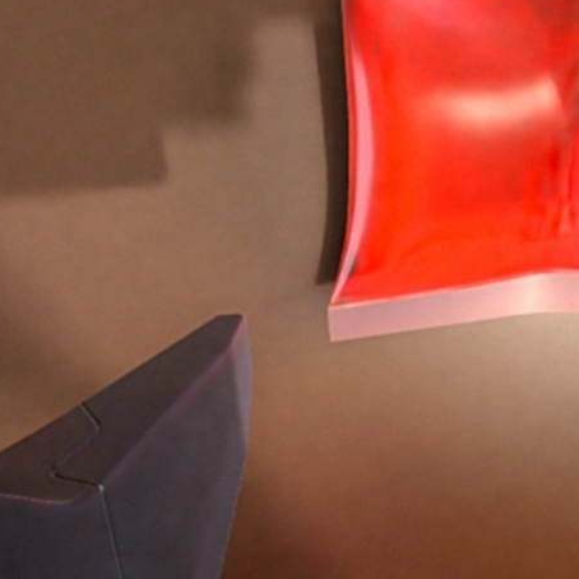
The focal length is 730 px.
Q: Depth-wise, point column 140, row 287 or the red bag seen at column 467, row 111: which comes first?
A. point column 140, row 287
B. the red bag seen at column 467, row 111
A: B. the red bag seen at column 467, row 111
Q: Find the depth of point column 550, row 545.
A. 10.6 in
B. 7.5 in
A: B. 7.5 in
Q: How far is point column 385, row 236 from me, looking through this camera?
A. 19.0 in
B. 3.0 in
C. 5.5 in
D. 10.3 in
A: C. 5.5 in
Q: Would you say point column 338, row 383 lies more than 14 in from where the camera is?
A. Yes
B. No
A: B. No
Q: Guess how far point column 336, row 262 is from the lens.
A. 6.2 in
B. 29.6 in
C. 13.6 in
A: A. 6.2 in
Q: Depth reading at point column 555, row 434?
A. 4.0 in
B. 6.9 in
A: B. 6.9 in
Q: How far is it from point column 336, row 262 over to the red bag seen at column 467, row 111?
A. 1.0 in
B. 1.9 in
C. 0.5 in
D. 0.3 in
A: B. 1.9 in
